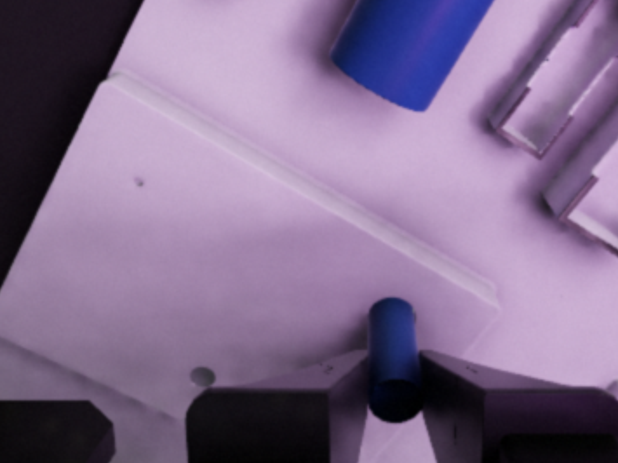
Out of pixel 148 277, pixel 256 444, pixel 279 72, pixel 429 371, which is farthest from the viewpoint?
pixel 148 277

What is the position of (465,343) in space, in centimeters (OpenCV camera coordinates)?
(5.6, 4.0, 22.0)

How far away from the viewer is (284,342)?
22.6 cm

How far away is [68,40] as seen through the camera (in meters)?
0.206

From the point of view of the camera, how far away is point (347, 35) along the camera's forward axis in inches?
6.53

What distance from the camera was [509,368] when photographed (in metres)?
0.240

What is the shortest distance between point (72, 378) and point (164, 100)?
12.4 cm

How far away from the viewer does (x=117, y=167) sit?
201 mm

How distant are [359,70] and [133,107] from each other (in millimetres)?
72

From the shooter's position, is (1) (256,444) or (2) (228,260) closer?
(1) (256,444)

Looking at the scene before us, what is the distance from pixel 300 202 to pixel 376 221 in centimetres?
3.0

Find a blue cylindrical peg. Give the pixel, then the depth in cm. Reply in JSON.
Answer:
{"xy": [396, 382], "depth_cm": 17.7}

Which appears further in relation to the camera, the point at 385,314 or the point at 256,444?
the point at 385,314

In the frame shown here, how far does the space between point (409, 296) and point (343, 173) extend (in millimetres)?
48

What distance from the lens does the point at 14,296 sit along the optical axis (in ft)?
0.744

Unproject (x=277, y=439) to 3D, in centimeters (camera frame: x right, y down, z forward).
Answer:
(-0.6, 4.2, 13.0)

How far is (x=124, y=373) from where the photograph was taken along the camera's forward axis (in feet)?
0.781

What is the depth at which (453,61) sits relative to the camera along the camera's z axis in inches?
6.52
